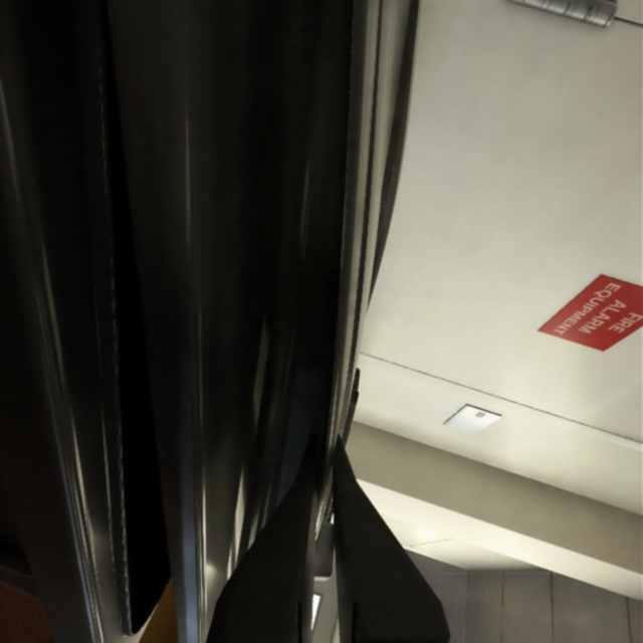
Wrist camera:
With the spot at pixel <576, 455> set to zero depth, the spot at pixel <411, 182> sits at -701 millimetres.
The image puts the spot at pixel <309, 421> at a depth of 174 millimetres.
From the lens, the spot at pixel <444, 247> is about 813 millimetres away.
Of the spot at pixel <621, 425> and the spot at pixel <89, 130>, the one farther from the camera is the spot at pixel <621, 425>.
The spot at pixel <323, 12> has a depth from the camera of 99 millimetres.
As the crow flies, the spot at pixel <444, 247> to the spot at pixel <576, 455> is 1067 millimetres.
